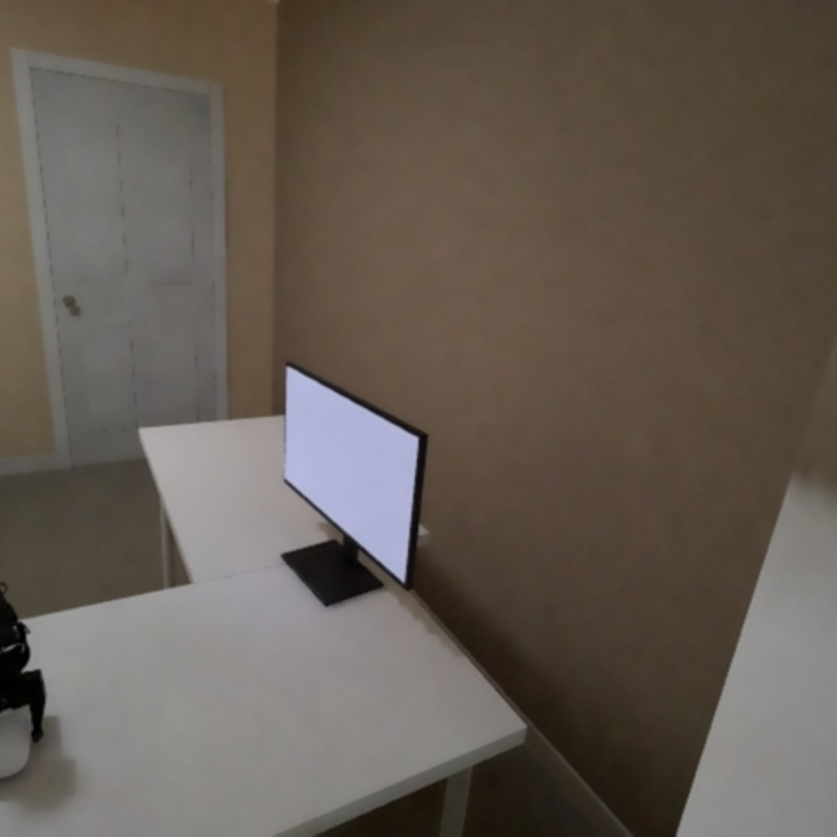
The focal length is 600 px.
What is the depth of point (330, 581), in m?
1.326
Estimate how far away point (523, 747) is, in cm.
185.9
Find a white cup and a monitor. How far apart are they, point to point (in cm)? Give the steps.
White cup: at (9, 747), depth ≈ 82.7 cm
Monitor: at (354, 469), depth ≈ 124.3 cm
Offset in the image plane ≈ 56.6 cm
Depth offset = 124.3 - 82.7 = 41.6 cm
Distance = sqrt(offset in the image plane^2 + depth offset^2) = sqrt(56.6^2 + 41.6^2) = 70.2 cm
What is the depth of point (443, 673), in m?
1.100
